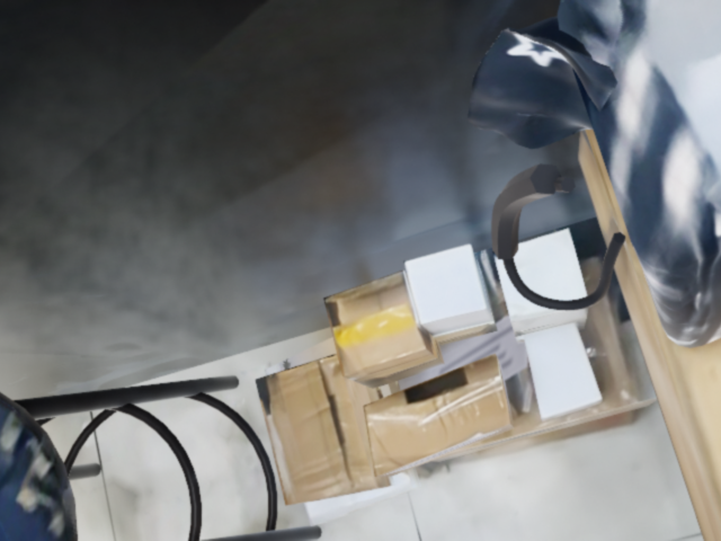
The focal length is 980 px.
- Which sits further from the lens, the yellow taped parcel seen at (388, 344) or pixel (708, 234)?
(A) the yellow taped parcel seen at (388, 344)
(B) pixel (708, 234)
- A
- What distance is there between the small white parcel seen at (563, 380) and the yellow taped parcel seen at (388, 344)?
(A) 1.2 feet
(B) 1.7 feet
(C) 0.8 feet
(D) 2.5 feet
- C
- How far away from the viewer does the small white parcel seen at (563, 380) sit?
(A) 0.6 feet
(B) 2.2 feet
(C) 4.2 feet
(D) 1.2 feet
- C
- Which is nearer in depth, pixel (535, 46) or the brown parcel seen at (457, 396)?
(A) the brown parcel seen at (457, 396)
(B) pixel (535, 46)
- B
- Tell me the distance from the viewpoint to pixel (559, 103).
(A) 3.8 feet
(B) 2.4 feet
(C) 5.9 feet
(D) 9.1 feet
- B
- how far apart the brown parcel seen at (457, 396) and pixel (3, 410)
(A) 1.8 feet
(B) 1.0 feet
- A
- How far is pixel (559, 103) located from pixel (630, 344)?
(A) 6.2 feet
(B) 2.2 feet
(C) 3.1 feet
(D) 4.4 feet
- B
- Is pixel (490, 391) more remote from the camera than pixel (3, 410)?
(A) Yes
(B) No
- A
